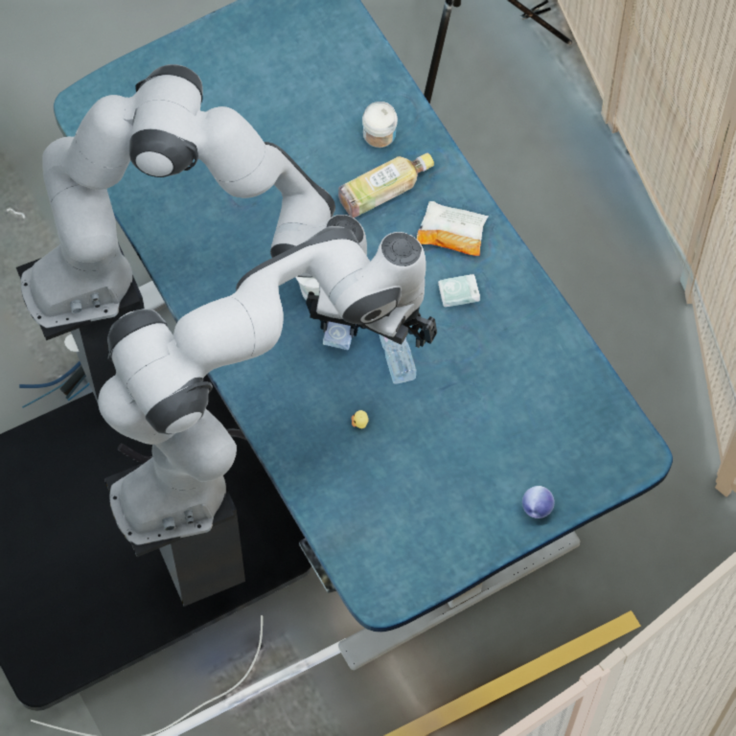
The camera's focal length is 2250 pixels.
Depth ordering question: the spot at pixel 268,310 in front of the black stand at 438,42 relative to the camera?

Yes

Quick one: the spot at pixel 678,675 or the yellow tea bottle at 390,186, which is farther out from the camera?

The farther one is the yellow tea bottle at 390,186.

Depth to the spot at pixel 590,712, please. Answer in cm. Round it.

Close to 338 cm.

